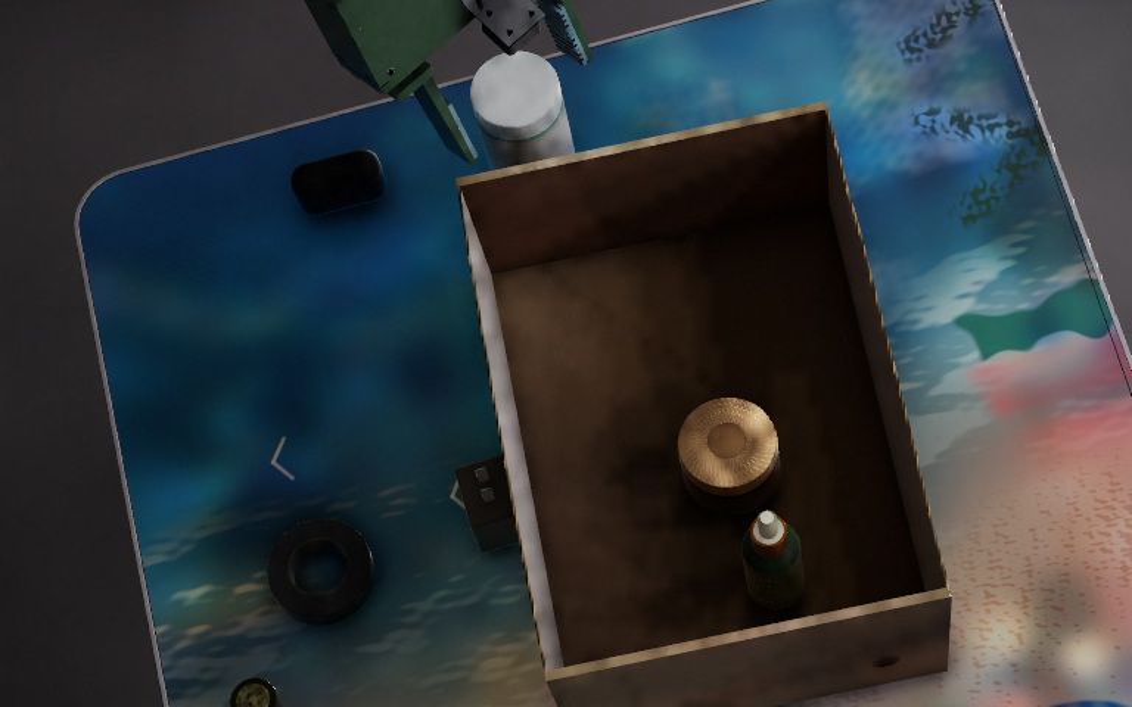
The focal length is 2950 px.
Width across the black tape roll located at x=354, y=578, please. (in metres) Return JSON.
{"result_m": 0.06}
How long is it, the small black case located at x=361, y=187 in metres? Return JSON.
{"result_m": 0.05}
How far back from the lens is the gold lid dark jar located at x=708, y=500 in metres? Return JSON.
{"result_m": 1.62}
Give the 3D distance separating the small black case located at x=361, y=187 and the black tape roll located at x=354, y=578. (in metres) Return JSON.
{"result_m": 0.24}
